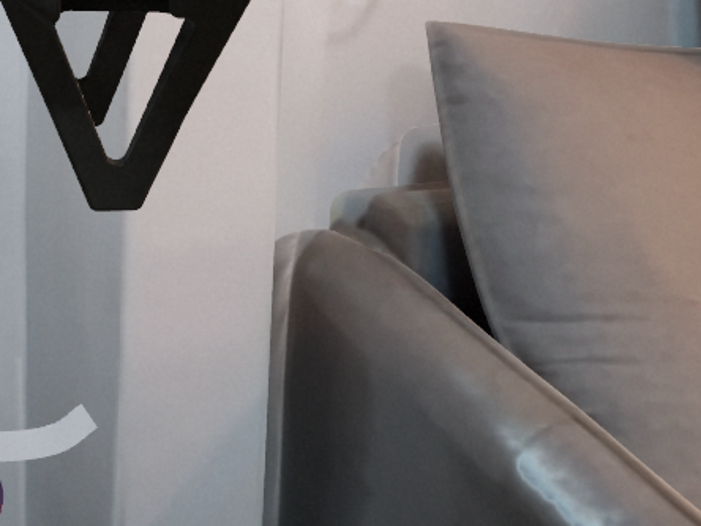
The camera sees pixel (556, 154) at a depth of 1.184 m.
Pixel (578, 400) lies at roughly 1.108 m from the camera.
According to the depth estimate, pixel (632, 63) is 1.245 m from the camera.
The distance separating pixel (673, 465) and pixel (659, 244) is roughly 0.192 m.
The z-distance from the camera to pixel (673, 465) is 1.093 m.
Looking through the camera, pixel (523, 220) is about 1.165 m away.
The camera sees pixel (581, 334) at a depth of 1.134 m.
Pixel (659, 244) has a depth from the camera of 1.180 m.
